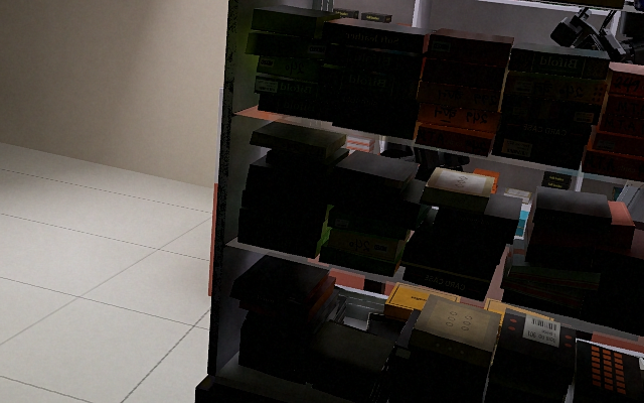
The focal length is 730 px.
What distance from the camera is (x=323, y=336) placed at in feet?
3.821

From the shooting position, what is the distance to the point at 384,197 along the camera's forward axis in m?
1.033

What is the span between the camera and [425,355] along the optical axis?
3.606ft

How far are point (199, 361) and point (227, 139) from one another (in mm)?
1729

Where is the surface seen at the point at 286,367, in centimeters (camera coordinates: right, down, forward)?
(-5.8, 26.8, 117.9)

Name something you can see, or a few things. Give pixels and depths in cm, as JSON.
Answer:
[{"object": "box", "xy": [499, 221], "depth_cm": 100.0}]

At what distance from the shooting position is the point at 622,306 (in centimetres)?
96.9

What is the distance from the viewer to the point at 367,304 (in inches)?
56.03

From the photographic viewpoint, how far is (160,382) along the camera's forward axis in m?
2.487

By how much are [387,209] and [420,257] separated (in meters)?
0.082

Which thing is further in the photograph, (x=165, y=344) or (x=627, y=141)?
(x=165, y=344)

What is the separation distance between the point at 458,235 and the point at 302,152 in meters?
0.253

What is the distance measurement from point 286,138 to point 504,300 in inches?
15.32

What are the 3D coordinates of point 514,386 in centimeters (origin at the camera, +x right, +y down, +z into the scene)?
(28.1, 26.9, 106.2)

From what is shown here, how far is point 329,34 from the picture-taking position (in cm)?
99.8

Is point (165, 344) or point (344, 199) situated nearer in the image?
point (344, 199)

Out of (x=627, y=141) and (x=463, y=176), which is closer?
(x=627, y=141)

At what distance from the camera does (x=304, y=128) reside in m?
1.137
